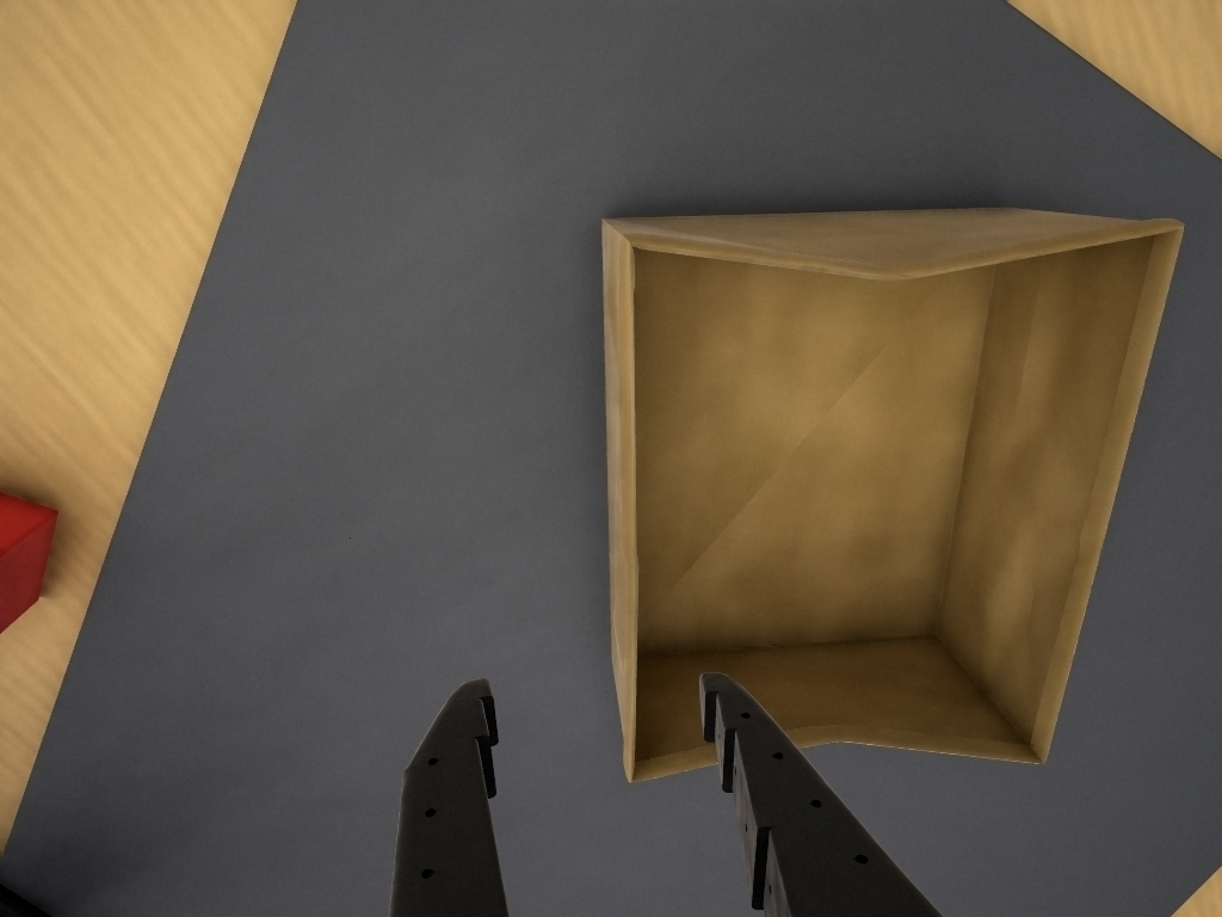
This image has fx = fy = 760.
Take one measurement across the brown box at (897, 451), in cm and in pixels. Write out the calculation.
True span ≈ 12.7 cm
Edges: (892, 210), (905, 748)
Span in the image = sqrt((905 - 892)^2 + (748 - 210)^2) = 538 px
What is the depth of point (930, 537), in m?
0.22
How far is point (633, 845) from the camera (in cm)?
25.6
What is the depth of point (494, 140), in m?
0.17
